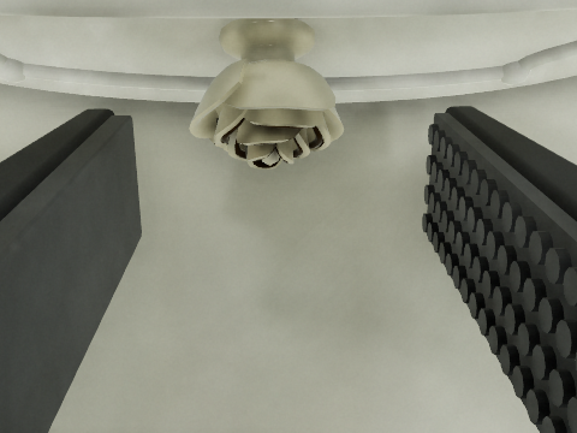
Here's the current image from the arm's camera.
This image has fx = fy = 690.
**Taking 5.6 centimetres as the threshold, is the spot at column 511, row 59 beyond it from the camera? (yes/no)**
Yes

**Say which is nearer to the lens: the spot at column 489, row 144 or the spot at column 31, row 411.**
The spot at column 31, row 411 is closest.

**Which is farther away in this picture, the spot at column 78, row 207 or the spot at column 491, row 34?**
That's the spot at column 491, row 34.

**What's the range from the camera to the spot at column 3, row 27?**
Depth: 11.7 centimetres.

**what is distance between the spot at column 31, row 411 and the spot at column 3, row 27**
approx 7.9 centimetres

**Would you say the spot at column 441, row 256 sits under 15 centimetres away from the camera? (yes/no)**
Yes

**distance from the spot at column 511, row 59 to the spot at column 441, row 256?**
I get 5.4 centimetres.

